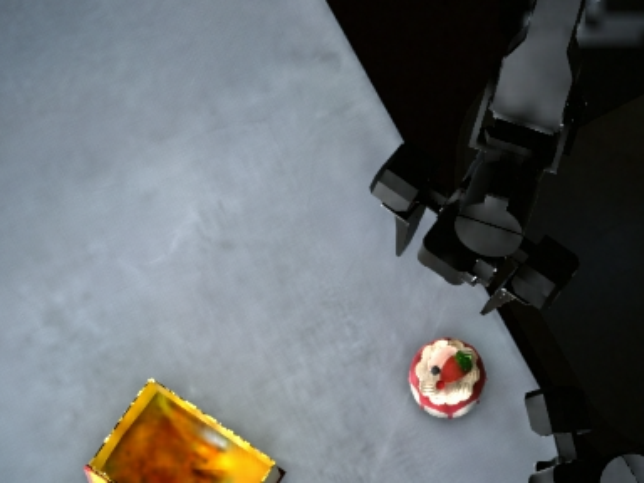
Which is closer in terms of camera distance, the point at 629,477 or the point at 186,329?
the point at 629,477

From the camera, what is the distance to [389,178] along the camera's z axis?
2834 millimetres

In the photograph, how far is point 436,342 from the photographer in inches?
115.36

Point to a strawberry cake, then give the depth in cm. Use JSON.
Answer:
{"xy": [450, 391], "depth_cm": 292.3}

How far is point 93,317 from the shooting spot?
9.826 ft

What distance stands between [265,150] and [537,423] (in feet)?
1.51

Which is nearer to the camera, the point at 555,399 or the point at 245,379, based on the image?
the point at 555,399

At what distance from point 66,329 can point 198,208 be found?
0.16 metres

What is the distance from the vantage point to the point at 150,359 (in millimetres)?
2986

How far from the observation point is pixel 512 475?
9.687ft

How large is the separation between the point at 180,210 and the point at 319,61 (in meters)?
0.19

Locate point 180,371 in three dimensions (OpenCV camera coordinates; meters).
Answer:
(-0.128, 0.117, 2.983)

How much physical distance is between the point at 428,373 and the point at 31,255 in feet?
1.25

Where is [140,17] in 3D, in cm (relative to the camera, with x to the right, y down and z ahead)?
(-16.7, -20.6, 304.6)

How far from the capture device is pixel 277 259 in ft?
9.84

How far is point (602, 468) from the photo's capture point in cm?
265.4

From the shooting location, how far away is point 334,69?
119.28 inches
